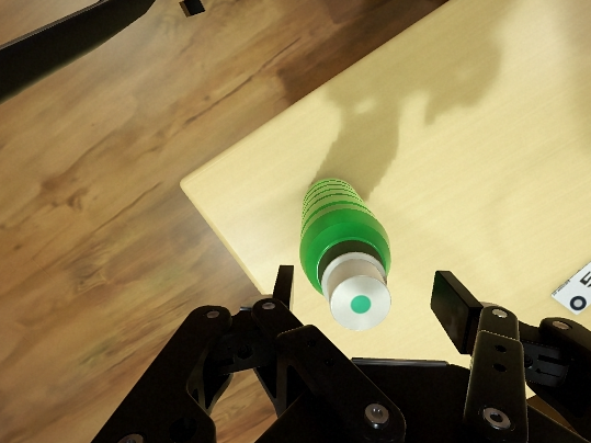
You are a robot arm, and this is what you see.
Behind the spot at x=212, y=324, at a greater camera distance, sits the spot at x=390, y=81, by 22 cm.
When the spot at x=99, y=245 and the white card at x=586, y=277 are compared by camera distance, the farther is the spot at x=99, y=245.
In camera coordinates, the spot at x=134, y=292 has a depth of 90 cm.
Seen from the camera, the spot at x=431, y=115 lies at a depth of 33 cm.
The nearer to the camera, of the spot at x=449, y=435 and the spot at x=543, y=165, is the spot at x=449, y=435.
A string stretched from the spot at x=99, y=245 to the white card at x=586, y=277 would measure 99 cm.
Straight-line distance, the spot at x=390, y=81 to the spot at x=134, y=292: 85 cm.
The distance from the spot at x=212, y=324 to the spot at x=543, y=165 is 39 cm.
